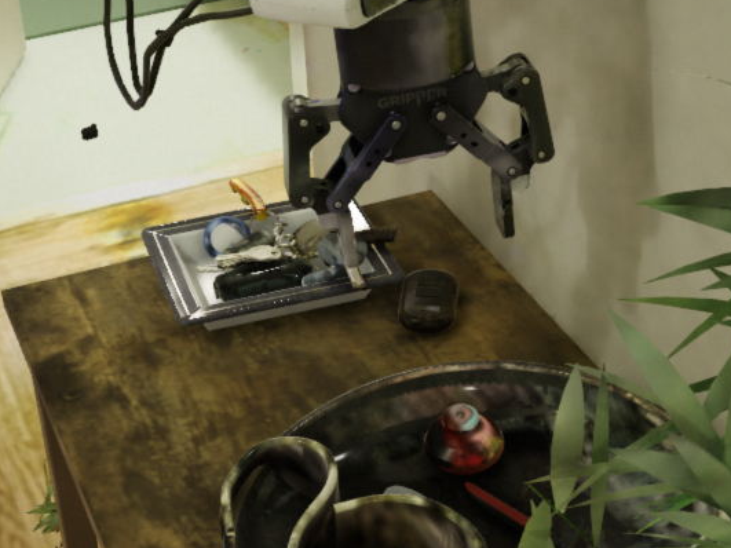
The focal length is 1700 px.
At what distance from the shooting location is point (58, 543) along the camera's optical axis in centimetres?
217.5

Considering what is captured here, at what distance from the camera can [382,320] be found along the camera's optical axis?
1.194 metres

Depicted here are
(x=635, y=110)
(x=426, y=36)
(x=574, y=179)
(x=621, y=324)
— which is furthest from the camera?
(x=574, y=179)

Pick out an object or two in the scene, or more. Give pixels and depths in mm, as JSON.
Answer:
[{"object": "small red ornament", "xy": [479, 449], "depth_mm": 1008}]

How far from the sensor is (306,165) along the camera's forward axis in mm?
930

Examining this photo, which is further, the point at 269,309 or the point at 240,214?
the point at 240,214

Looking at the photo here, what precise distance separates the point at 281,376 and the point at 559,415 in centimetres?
72.9

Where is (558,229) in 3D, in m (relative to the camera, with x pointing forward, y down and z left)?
(1.149, -0.030, -0.130)

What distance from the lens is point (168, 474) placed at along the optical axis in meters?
1.053

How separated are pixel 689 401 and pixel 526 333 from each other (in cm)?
77.0

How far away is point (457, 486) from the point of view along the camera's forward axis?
101.1cm

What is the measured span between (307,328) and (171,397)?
0.118m

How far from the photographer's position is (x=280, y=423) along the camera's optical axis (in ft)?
3.589

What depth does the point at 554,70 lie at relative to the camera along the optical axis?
3.602 feet

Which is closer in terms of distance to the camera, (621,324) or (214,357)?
(621,324)

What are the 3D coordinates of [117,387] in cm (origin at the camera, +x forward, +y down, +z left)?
(113.7, 7.6, 16.6)

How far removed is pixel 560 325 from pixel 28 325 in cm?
37.8

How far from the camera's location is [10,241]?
2.859 m
